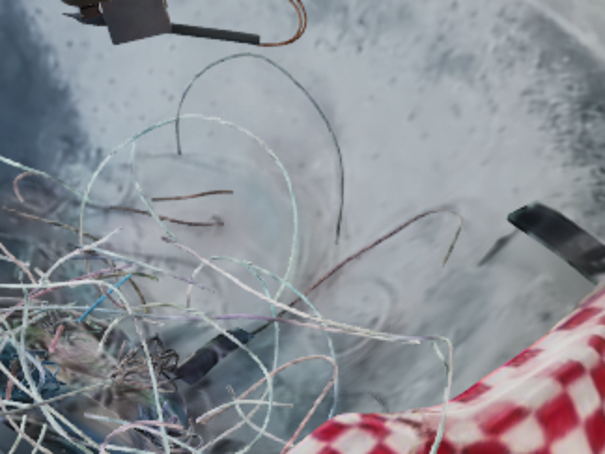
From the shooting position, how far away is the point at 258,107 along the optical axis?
2.160 meters

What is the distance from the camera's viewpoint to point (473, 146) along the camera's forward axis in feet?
6.792

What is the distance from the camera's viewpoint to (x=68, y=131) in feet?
7.191

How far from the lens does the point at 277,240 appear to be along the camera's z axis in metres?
2.149

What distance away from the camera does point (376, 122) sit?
212.1cm

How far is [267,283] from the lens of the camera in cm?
214.5

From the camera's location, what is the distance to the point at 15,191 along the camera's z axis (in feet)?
7.060

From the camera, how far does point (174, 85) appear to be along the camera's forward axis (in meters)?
2.179

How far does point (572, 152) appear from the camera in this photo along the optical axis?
6.603ft
